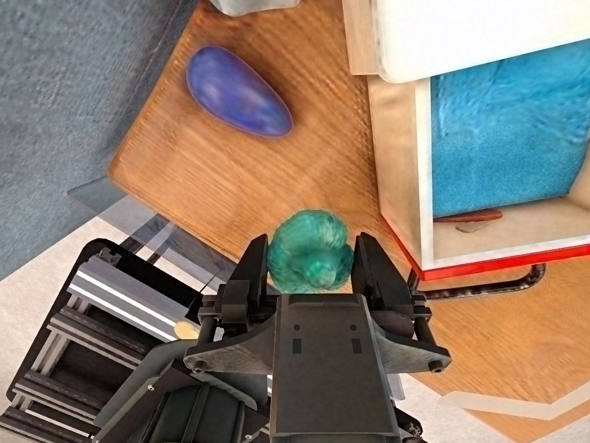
camera depth of the spot at pixel 137,349 (centimetres) ... 33
camera-to-purple toy eggplant @ 237,101 distance (centimetres) ... 17
the spot at pixel 31,159 z distance from camera (centimetres) ... 16
which nearer the green broccoli @ 299,264 vs the spot at pixel 110,100 ... green broccoli @ 299,264
measured depth of the spot at pixel 524,359 (centimetres) ... 31
